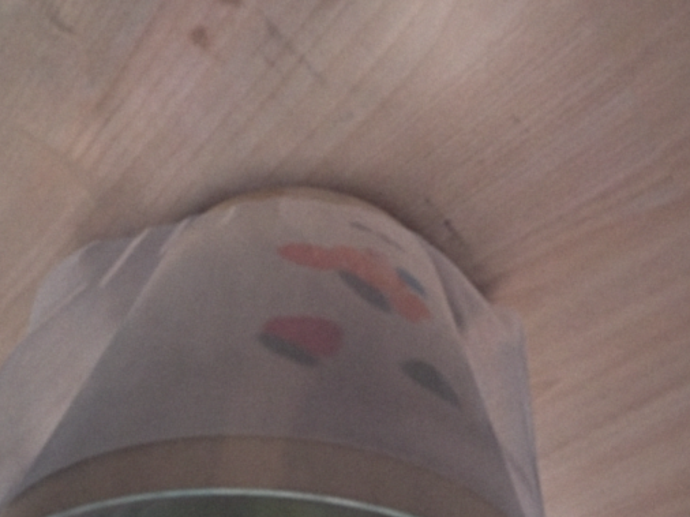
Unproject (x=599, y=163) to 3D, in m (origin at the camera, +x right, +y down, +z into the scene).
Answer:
(0.094, -0.036, 0.183)

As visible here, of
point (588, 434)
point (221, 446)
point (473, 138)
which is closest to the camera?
point (221, 446)

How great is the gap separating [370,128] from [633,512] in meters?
0.290

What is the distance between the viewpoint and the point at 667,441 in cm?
26.4

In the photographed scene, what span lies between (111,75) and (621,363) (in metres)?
0.252

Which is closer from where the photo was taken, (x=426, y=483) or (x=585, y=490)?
(x=426, y=483)

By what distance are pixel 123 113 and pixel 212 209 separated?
0.045 metres

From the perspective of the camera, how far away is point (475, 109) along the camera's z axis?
6.73 inches

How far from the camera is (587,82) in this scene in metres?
0.168

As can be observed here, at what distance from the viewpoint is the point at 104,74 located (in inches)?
6.24

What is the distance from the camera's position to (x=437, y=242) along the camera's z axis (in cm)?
19.7

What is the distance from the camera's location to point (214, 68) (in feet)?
0.523

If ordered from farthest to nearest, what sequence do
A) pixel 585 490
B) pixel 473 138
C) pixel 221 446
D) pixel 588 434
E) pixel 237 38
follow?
pixel 585 490 > pixel 588 434 > pixel 473 138 > pixel 237 38 > pixel 221 446

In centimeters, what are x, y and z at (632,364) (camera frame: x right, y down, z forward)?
(13.7, 5.2, 23.5)

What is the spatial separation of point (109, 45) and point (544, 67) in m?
0.146

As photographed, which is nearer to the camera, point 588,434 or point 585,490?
point 588,434

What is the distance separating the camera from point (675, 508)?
0.969 feet

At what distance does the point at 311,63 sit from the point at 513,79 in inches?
2.73

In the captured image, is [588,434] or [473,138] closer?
[473,138]

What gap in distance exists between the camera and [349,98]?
16.7cm

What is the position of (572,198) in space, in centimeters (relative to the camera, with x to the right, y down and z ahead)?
(8.8, -2.3, 19.0)

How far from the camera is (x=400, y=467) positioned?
0.082 metres

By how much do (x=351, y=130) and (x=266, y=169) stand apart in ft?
0.114
